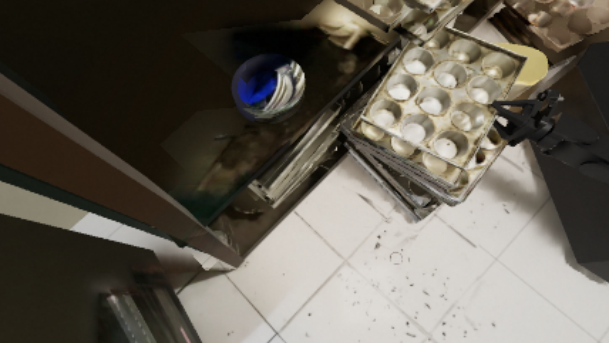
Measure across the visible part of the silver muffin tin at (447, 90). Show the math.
Physical size ≈ 27.0 cm
Opposite edges: (394, 61), (496, 117)
Size in the image = √((496 − 394)² + (117 − 61)²) = 116 px
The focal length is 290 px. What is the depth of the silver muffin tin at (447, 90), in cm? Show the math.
Distance = focal length × physical size / size in the image = 290 × 27.0 / 116 = 67.5 cm
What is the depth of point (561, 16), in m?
1.006
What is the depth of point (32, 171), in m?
0.194
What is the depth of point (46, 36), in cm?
54.4
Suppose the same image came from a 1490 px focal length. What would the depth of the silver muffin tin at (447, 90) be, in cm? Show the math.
Distance = focal length × physical size / size in the image = 1490 × 27.0 / 116 = 346.8 cm
